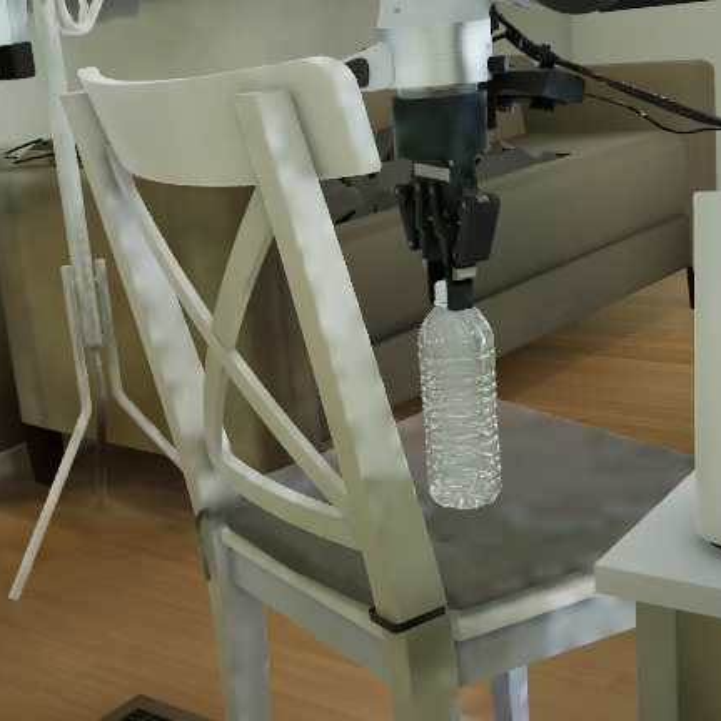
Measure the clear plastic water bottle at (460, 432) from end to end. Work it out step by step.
Real size ≈ 16.8 cm
Opposite edges: (454, 312), (465, 508)
Size in pixels = sqrt((465 - 454)^2 + (508 - 312)^2) = 196 px
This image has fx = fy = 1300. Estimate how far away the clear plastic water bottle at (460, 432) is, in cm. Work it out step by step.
Depth = focal length * real size / size in pixels = 1300 * 16.8 / 196 = 111.4 cm
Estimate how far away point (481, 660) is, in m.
1.10
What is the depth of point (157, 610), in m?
2.21
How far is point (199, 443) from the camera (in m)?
1.29
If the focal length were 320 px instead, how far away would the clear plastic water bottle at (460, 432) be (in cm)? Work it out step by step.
Depth = focal length * real size / size in pixels = 320 * 16.8 / 196 = 27.4 cm
